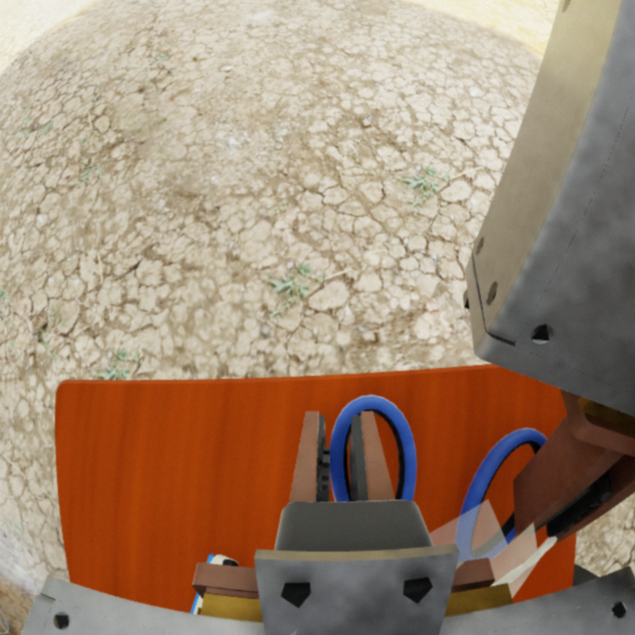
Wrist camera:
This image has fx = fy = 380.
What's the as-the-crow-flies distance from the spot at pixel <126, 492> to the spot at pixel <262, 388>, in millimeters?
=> 82 millimetres
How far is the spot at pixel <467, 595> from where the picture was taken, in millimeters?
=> 63 millimetres
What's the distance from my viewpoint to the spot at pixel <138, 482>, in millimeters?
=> 145 millimetres
